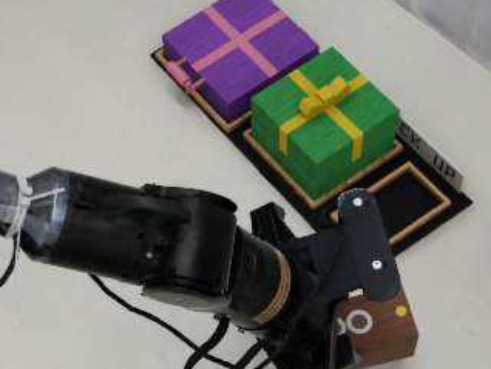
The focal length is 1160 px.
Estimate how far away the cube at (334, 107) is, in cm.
97.7
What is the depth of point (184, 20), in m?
1.142
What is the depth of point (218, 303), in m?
0.695
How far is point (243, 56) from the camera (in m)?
1.067
